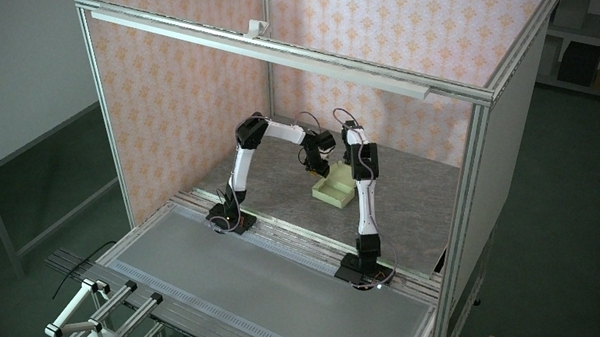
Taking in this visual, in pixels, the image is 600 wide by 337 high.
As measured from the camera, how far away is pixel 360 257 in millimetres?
2166

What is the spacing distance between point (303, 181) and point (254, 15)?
0.793m

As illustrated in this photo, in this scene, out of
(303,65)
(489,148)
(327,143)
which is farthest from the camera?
(327,143)

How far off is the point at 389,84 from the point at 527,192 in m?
2.705

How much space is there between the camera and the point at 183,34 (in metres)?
1.696

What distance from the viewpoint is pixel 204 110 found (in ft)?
8.638

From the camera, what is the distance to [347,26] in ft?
8.709

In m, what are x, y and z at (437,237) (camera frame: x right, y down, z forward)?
(0.543, 0.272, 2.373)

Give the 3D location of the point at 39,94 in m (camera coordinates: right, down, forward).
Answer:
(-1.303, -0.373, 3.013)

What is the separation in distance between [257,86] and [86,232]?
4.789 feet

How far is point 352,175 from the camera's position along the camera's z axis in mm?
2155

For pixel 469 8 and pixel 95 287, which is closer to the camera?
pixel 95 287

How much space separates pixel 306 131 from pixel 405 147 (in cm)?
66.7

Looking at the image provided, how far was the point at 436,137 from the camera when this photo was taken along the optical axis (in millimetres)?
2724

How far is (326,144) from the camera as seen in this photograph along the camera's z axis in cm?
243.0

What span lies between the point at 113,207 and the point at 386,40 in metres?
2.092

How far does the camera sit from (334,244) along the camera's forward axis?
7.805ft

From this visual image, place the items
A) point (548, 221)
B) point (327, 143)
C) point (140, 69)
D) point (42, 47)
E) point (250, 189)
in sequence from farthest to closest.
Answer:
point (548, 221)
point (42, 47)
point (250, 189)
point (327, 143)
point (140, 69)

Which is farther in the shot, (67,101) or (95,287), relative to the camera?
(67,101)

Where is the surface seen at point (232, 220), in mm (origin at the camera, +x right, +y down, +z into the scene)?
(-274, 211, 2443)

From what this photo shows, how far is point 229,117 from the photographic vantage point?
9.268 ft

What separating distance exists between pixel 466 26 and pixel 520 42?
2.485ft

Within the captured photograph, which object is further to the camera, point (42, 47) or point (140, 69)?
point (42, 47)
